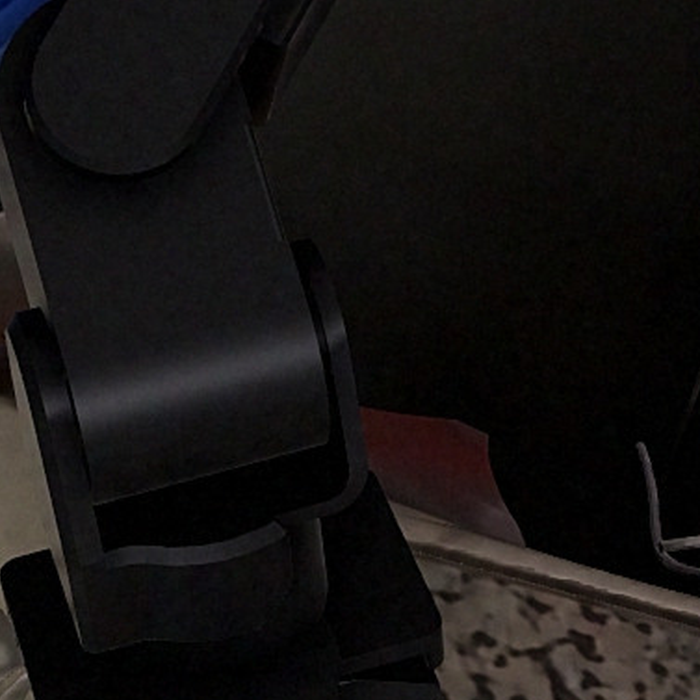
1. Camera-to-surface at (179, 511) range in mm?
Approx. 678 mm
2. How far into the scene is the surface at (19, 39), counting from the camera in mm?
Approx. 657 mm
3. depth of the surface at (49, 383)
Use mm.
Approx. 648 mm
4. distance from camera to the surface at (338, 650) in mm?
Approx. 704 mm
5. how far between the surface at (338, 650) and the surface at (49, 383)
Use mm.
Approx. 108 mm
6. Is the surface at (104, 188) less than 1400 mm from the camera? Reply YES or NO.
YES
7. What's the depth to the surface at (364, 513) in mm?
Approx. 744 mm
